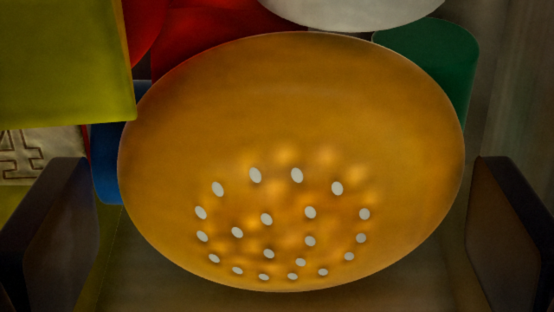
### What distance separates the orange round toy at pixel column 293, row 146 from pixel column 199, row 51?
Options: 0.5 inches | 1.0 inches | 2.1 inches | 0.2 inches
1.0 inches

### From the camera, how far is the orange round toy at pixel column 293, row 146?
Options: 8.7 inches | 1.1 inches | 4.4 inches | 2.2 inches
4.4 inches

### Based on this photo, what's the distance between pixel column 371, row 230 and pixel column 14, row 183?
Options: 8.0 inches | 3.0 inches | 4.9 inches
3.0 inches

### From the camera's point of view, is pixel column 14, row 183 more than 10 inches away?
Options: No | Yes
No

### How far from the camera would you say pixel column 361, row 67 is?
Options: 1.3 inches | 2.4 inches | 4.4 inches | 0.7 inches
4.4 inches

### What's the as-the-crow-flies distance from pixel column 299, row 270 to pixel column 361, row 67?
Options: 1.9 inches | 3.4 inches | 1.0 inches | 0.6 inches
1.9 inches

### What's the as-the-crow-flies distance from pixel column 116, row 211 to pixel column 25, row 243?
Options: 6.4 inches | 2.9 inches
2.9 inches

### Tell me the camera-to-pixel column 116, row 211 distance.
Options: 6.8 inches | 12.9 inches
6.8 inches

